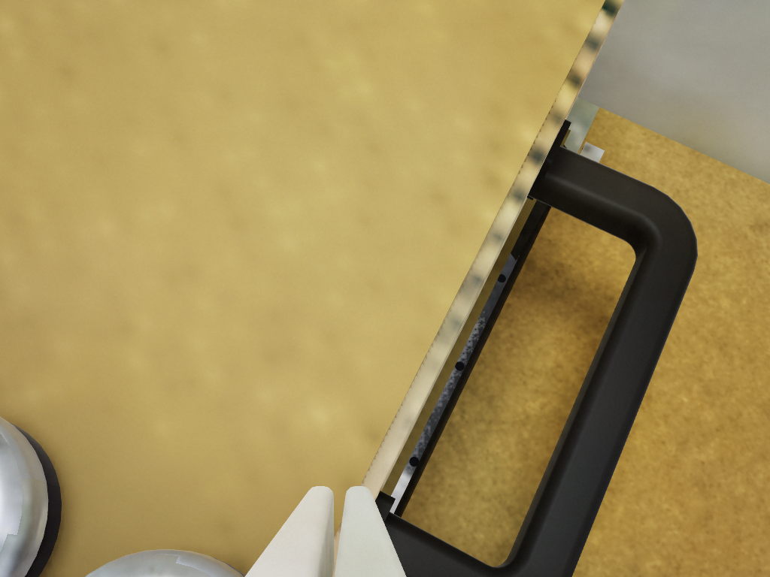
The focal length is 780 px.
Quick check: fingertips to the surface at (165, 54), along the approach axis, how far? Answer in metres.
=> 0.178 metres
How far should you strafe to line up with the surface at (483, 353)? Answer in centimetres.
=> right: 7.2 centimetres
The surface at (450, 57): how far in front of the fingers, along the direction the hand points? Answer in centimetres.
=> 18.3 centimetres
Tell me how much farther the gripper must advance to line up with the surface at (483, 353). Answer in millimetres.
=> 342 millimetres
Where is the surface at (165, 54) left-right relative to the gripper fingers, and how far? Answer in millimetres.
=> left: 81 millimetres
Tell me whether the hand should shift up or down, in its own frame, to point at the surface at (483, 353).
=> down
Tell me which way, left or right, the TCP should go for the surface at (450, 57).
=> right
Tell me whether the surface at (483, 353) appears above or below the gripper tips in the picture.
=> above
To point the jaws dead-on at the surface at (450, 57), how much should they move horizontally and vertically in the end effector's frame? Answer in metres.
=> right: 0.037 metres; up: 0.126 metres
